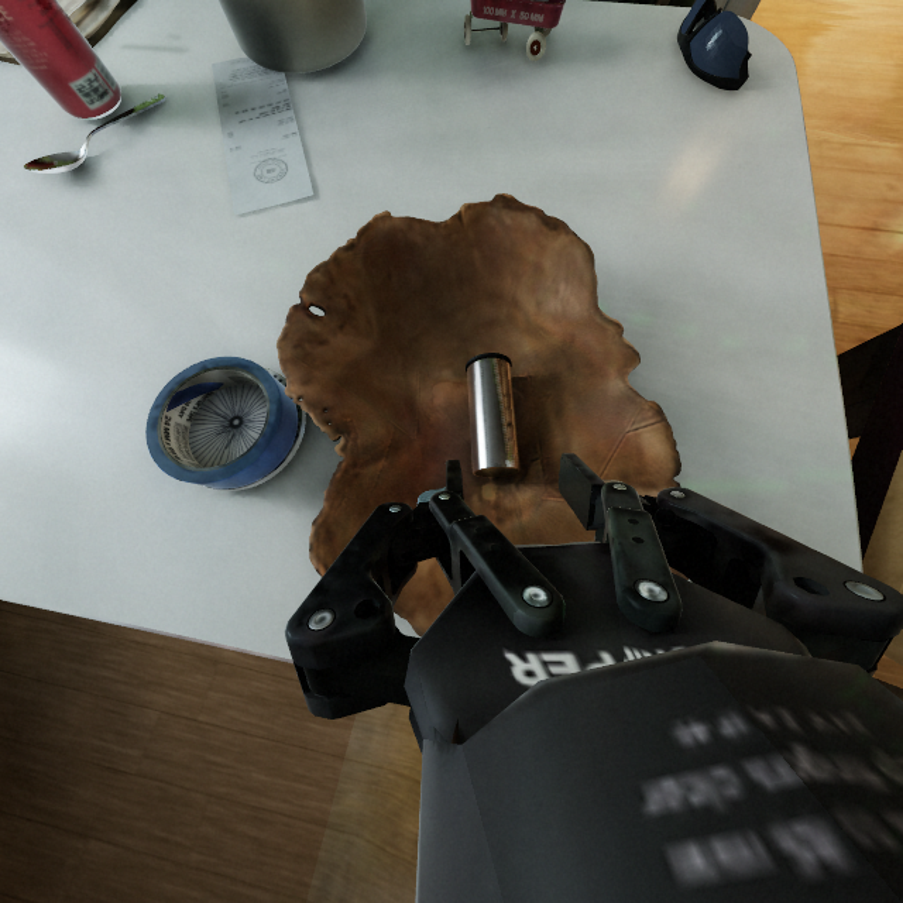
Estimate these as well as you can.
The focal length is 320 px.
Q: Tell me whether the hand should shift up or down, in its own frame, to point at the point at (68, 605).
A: Down
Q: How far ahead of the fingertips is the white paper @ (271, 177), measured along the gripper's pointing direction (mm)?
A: 253 millimetres
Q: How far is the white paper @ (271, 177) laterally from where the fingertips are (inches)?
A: Left 8.3 inches
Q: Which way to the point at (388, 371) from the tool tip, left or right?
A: Left
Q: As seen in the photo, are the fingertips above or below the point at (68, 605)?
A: Above
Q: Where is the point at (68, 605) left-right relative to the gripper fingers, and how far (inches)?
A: Left 11.8 inches
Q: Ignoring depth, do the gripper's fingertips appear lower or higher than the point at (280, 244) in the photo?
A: Lower
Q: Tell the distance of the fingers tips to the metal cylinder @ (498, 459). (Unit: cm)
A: 3.1 centimetres
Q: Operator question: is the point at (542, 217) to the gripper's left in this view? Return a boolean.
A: False
